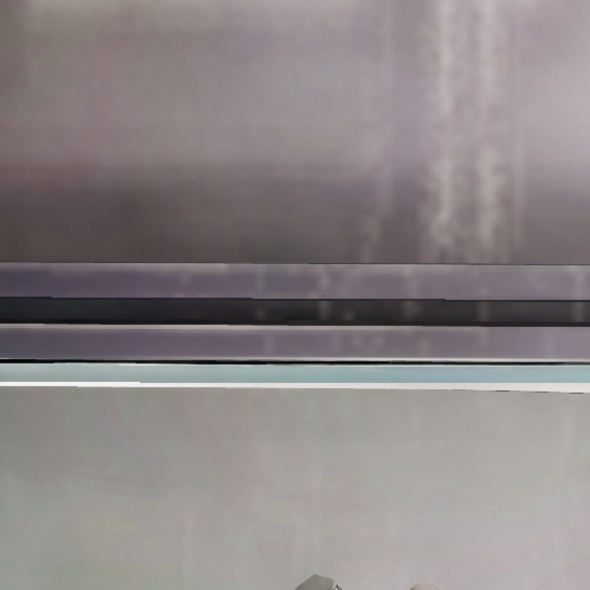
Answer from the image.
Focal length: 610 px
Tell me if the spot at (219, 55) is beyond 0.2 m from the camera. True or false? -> False.
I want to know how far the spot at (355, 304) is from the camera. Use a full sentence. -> The spot at (355, 304) sits 0.13 m from the camera.
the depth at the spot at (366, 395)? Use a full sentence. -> The spot at (366, 395) appears at a camera distance of 0.14 m.
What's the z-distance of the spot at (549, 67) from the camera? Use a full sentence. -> The camera's distance to the spot at (549, 67) comes out to 0.14 m.
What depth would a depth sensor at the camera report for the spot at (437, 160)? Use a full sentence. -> The range from the camera to the spot at (437, 160) is 0.14 m.
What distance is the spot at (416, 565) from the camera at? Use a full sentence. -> From the viewpoint of this photo, the spot at (416, 565) is 0.14 m away.
